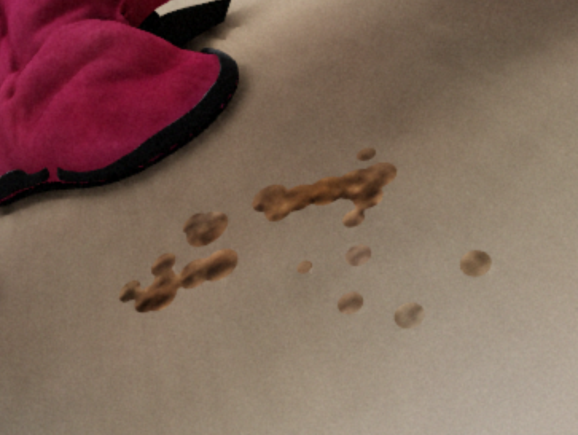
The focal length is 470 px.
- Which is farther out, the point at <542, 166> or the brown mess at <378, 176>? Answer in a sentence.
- It would be the brown mess at <378, 176>.
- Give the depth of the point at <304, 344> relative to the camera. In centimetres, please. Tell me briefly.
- 9.7 cm.
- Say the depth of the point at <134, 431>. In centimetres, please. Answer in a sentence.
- Its depth is about 9.8 cm.
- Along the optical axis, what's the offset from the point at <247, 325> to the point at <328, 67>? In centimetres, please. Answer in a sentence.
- That's about 6.6 cm.
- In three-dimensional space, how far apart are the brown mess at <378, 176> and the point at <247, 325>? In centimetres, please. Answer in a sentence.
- The distance is about 5.2 cm.
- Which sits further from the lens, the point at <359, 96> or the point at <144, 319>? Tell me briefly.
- The point at <359, 96>, I'd say.
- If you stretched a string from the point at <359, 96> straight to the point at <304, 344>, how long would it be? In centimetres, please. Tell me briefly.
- Around 8.9 cm.
